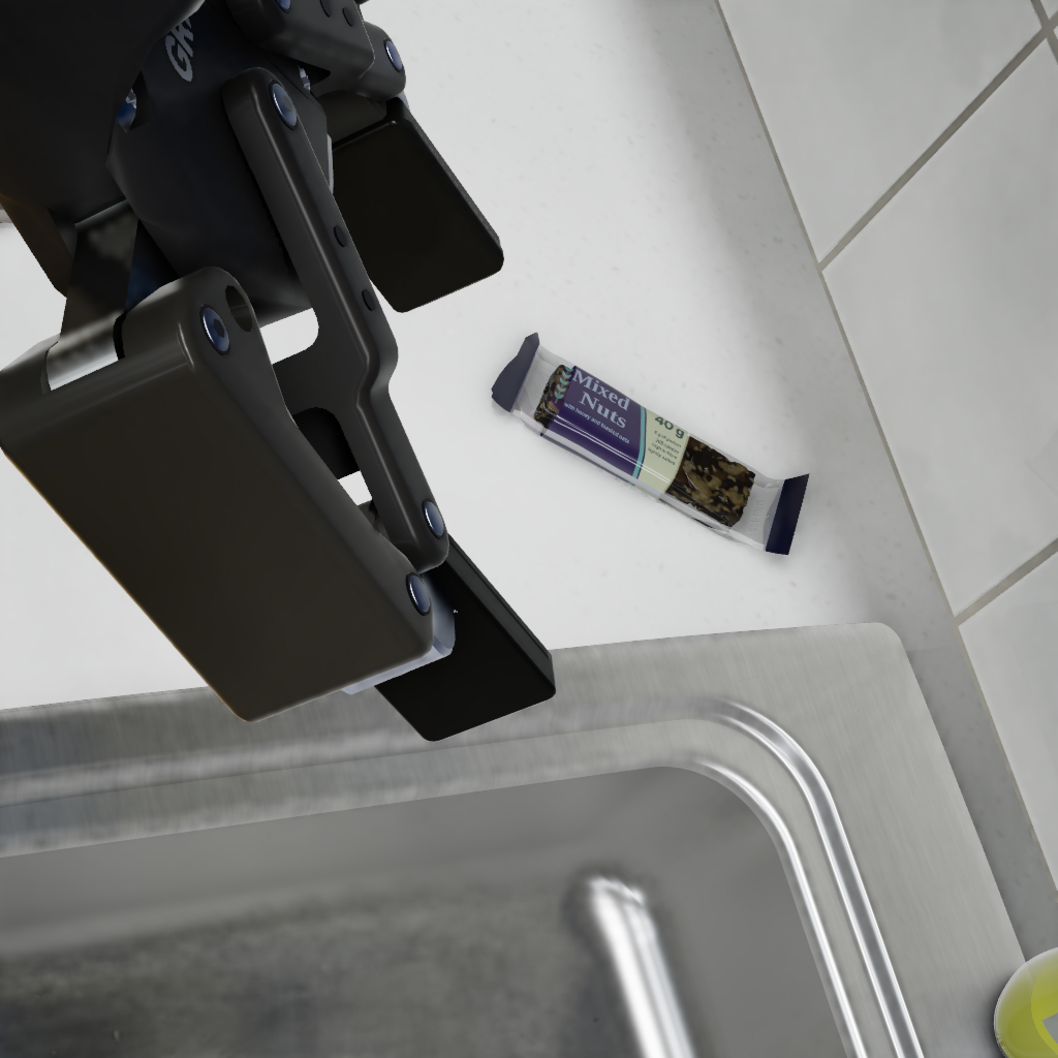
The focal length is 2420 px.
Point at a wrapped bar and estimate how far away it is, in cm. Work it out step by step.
Pixel: (541, 404)
Edge pixels: (503, 369), (797, 521)
Size in the image = sqrt((797 - 503)**2 + (521 - 369)**2) = 331 px
Actual size ~ 15.7 cm
Depth = focal length * actual size / size in the image = 2420 * 15.7 / 331 = 114.8 cm
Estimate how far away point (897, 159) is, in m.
1.185
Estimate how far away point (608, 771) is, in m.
1.062
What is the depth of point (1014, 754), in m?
1.140
